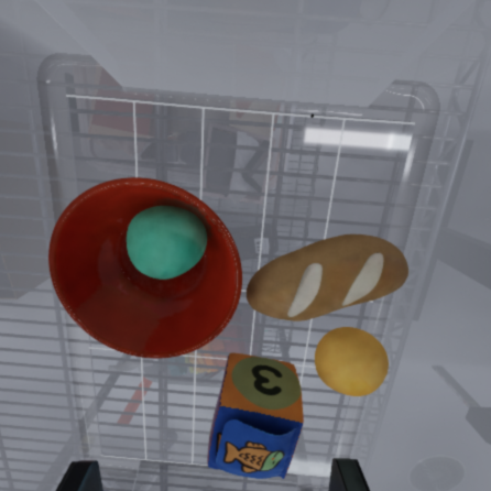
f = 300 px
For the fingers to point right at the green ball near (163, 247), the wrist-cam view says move up.
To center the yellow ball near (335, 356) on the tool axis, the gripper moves 9 centimeters to the right and 6 centimeters down.
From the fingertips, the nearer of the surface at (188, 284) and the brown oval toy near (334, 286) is the brown oval toy near (334, 286).
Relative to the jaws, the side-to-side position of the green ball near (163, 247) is 5 centimeters to the left.
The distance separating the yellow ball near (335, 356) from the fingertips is 19 centimeters.
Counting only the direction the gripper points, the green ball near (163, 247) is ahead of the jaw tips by 13 centimeters.
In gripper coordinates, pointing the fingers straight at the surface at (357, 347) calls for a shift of 11 centimeters to the right and 5 centimeters down.
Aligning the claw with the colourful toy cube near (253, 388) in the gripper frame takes 2 centimeters to the right and 9 centimeters down.
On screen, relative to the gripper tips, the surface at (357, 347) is higher.
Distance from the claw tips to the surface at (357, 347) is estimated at 19 centimeters.
